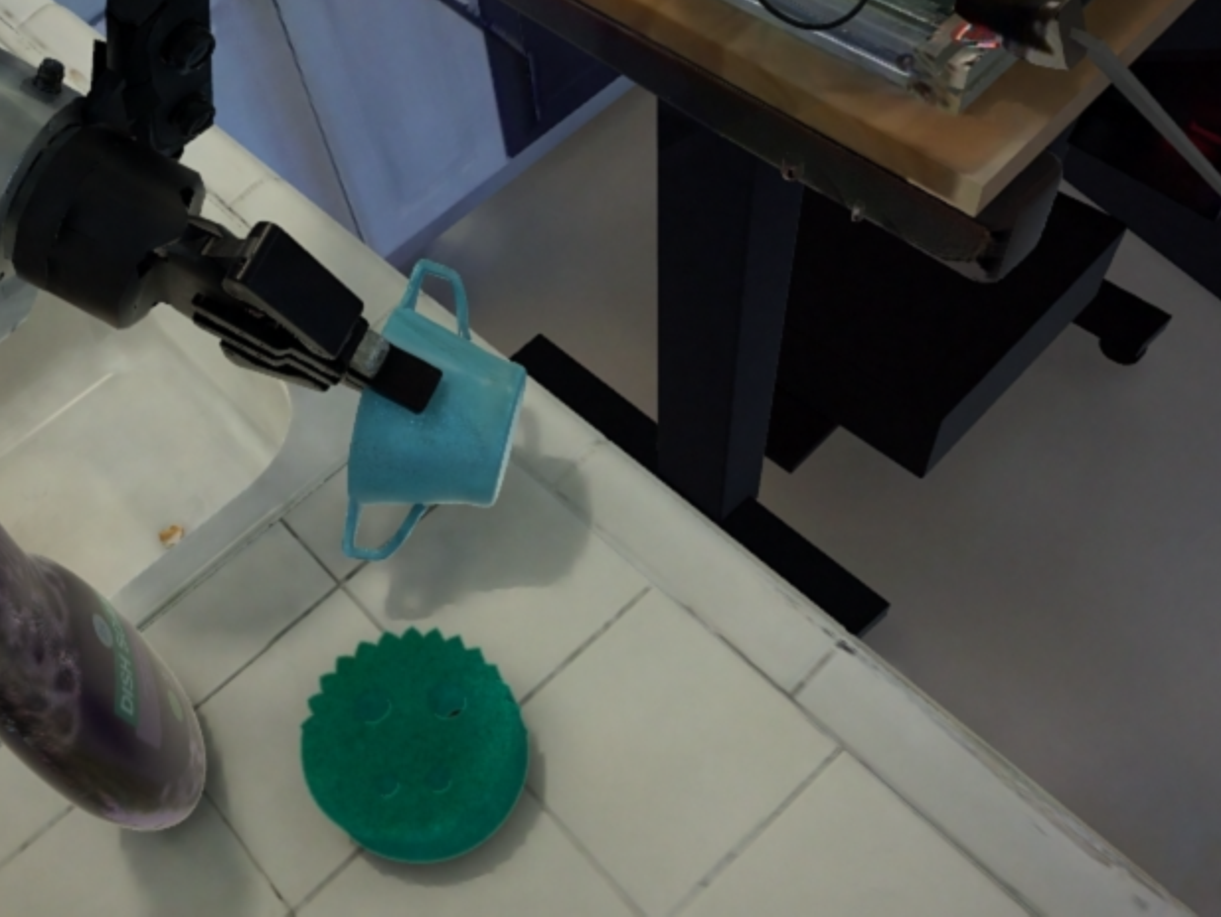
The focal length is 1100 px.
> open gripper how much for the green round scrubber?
9.7 cm
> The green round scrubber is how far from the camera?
48.7 cm
